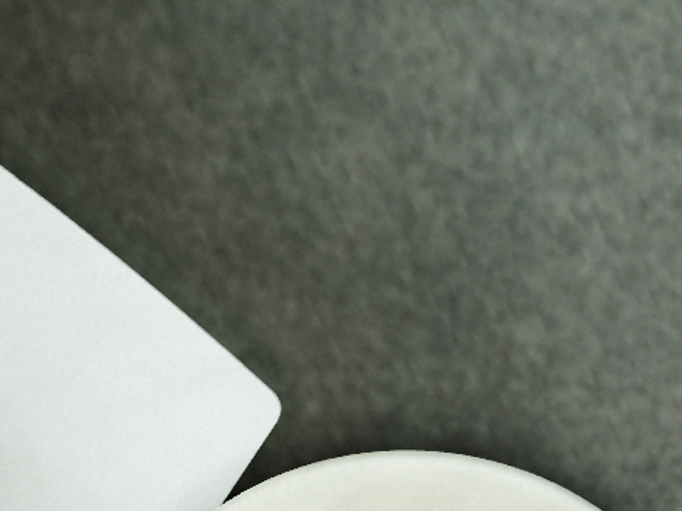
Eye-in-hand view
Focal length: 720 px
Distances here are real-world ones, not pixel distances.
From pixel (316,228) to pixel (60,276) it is 4 centimeters.
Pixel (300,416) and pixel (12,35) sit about 7 centimeters from each other.
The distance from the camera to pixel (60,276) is 12 centimeters.
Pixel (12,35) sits 12 centimeters from the camera.
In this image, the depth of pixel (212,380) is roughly 11 centimeters.
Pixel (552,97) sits 11 centimeters from the camera.
